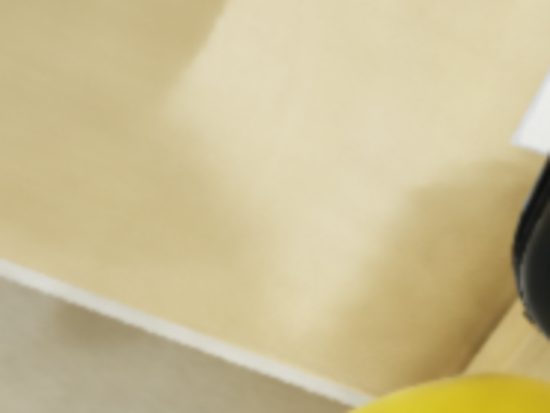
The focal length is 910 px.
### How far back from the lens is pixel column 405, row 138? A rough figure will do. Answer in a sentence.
From where the picture was taken, pixel column 405, row 138 is about 23 centimetres away.

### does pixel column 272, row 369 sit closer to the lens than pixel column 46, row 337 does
yes

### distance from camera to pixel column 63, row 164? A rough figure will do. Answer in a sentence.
The estimated depth of pixel column 63, row 164 from the camera is 24 centimetres.

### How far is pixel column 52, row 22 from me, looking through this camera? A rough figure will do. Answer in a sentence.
From where the picture was taken, pixel column 52, row 22 is about 22 centimetres away.

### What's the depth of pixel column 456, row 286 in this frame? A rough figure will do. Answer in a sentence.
The depth of pixel column 456, row 286 is 25 centimetres.

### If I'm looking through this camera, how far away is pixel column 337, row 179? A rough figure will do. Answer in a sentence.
From where the picture was taken, pixel column 337, row 179 is about 24 centimetres away.

